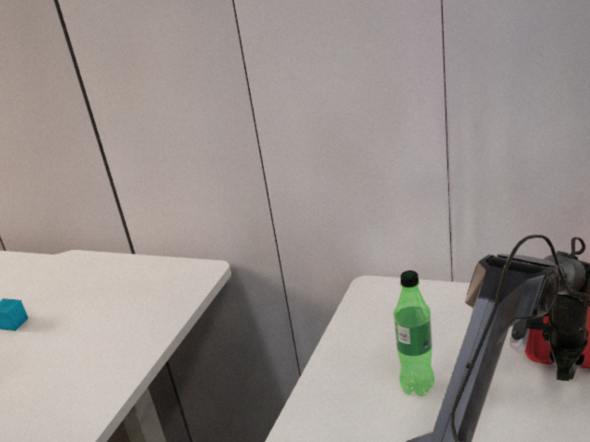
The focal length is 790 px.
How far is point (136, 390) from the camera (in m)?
1.511
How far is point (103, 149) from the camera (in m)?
1.791
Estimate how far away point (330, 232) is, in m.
1.721
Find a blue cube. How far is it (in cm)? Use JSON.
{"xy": [5, 312], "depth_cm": 169.2}
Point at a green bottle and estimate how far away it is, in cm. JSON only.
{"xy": [412, 319], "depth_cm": 130.5}
